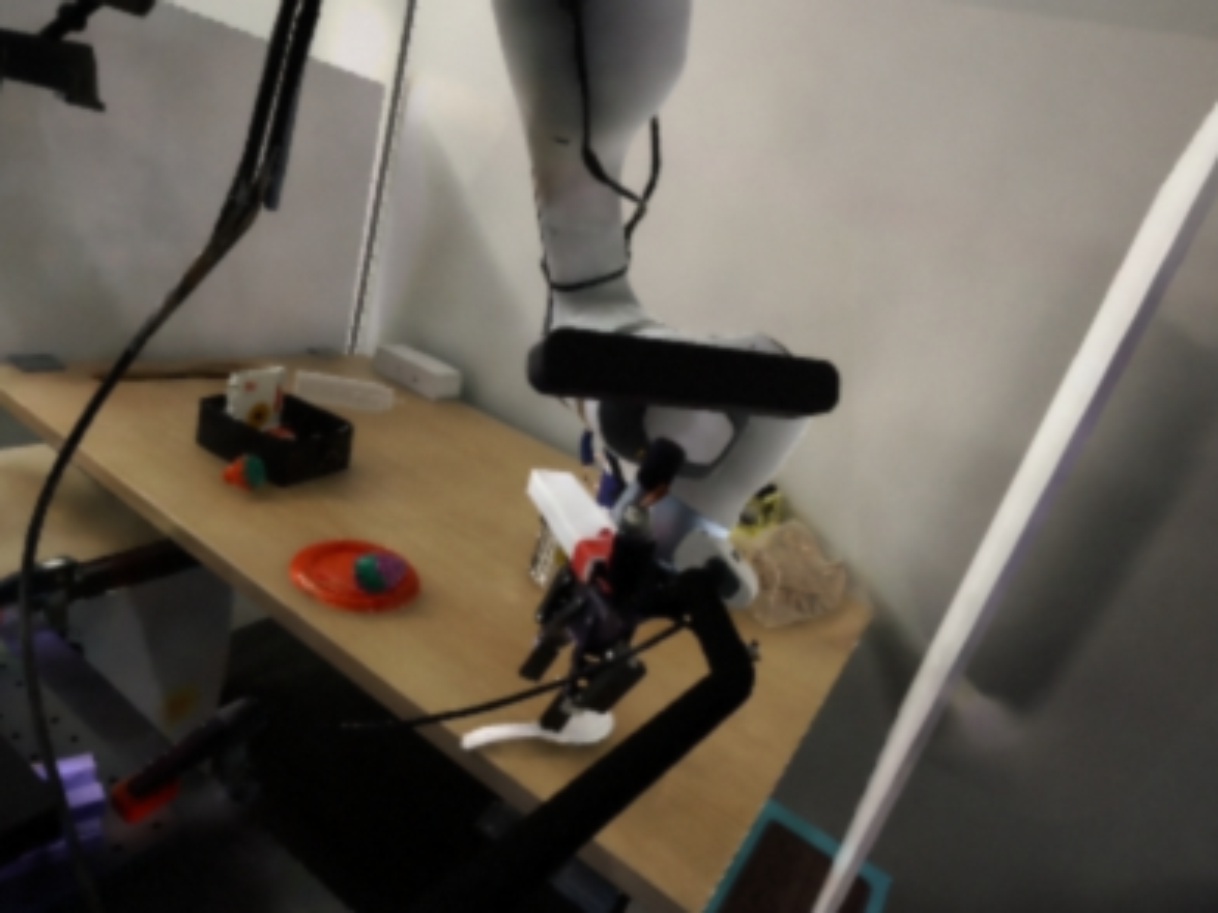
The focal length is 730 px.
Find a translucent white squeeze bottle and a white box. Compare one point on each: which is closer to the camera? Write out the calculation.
Translucent white squeeze bottle: pixel (349, 392), depth ≈ 127.2 cm
White box: pixel (448, 383), depth ≈ 148.6 cm
Compare the depths: 127.2 < 148.6
Closer to the camera: translucent white squeeze bottle
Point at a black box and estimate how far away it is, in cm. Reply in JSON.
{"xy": [302, 461], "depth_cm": 97.1}
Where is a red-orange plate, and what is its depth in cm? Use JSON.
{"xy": [337, 591], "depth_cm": 77.2}
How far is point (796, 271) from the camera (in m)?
1.149
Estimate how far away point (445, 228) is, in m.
1.496
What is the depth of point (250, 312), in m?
1.398
